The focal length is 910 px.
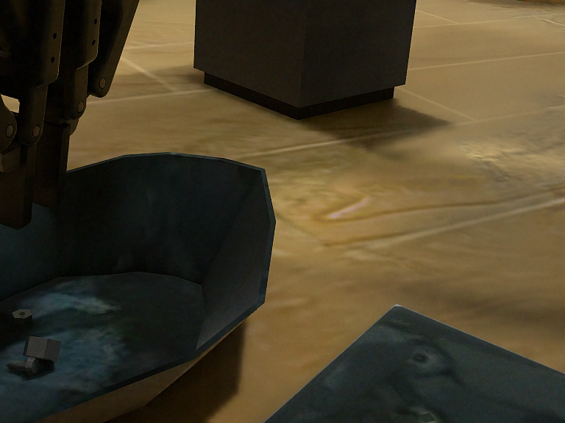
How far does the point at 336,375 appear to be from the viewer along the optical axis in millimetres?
373

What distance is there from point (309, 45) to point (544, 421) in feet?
1.305

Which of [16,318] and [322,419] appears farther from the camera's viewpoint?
[16,318]

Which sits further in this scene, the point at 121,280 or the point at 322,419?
the point at 121,280

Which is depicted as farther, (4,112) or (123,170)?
(123,170)

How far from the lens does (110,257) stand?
45.3cm

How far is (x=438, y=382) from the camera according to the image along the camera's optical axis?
374 millimetres

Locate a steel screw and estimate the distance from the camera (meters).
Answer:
(33,369), 0.366 meters

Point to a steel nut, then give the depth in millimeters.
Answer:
(47, 349), 369 millimeters

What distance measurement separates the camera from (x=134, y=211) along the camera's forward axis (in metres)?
0.459

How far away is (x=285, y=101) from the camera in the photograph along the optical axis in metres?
0.709

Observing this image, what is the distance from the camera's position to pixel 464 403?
362 millimetres

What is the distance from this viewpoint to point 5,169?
0.346 meters

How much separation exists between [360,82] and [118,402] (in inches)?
18.24

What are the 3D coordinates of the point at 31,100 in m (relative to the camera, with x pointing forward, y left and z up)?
(0.338, 0.094, 0.042)

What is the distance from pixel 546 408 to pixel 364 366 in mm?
75

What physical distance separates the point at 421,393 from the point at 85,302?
0.163 metres

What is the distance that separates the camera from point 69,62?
361mm

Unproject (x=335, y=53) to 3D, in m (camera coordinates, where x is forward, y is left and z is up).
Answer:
(0.708, -0.042, 0.124)
